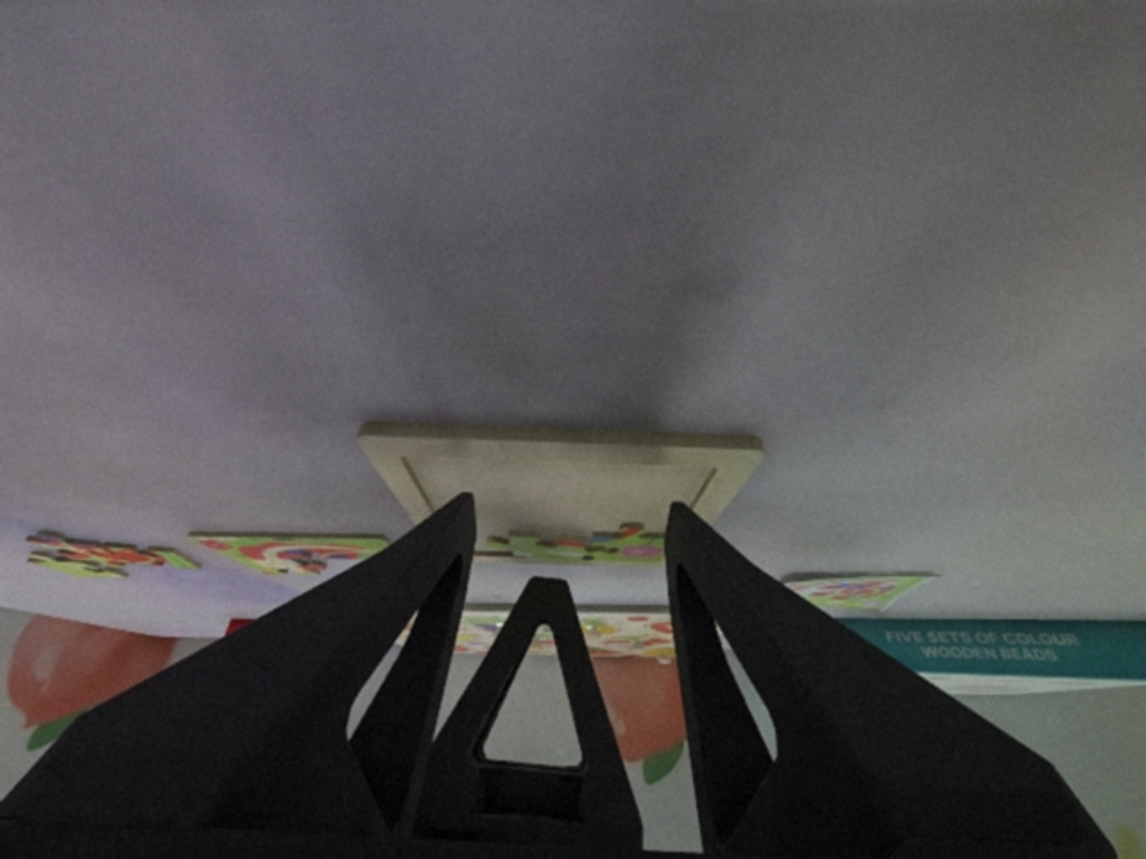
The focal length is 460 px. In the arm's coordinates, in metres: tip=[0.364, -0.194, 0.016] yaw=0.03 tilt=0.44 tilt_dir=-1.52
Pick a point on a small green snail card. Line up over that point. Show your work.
Small green snail card: at (829, 593)
Where the gripper would land: (573, 455)
Offset right in the image ≈ 0.142 m
Offset up in the image ≈ -0.142 m
Image right, in the arm's axes = (cos(yaw), sin(yaw)) = (cos(0.03), sin(0.03)) = (1.000, 0.030)
Image up, in the arm's axes = (-sin(yaw), cos(yaw)) = (-0.030, 1.000)
Move = offset right × image right + offset up × image up = 0.142 × (1.000, 0.030) + (-0.142) × (-0.030, 1.000) = (0.146, -0.138) m
New position = tip + move = (0.364, -0.194) + (0.146, -0.138) = (0.510, -0.332) m
Length of the move = √(0.146² + (-0.138)²) = 0.201 m
Lined up already (within 0.02 m)? 0.201 ≥ 0.02, so no
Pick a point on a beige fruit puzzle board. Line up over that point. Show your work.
Beige fruit puzzle board: at (631, 620)
Where the gripper would land: (573, 455)
Offset right in the image ≈ 0.044 m
Offset up in the image ≈ -0.209 m
Image right, in the arm's axes = (cos(yaw), sin(yaw)) = (cos(0.03), sin(0.03)) = (1.000, 0.030)
Image up, in the arm's axes = (-sin(yaw), cos(yaw)) = (-0.030, 1.000)
Move = offset right × image right + offset up × image up = 0.044 × (1.000, 0.030) + (-0.209) × (-0.030, 1.000) = (0.050, -0.208) m
New position = tip + move = (0.364, -0.194) + (0.050, -0.208) = (0.414, -0.402) m
Length of the move = √(0.050² + (-0.208)²) = 0.214 m
Lined up already (within 0.02 m)? 0.214 ≥ 0.02, so no
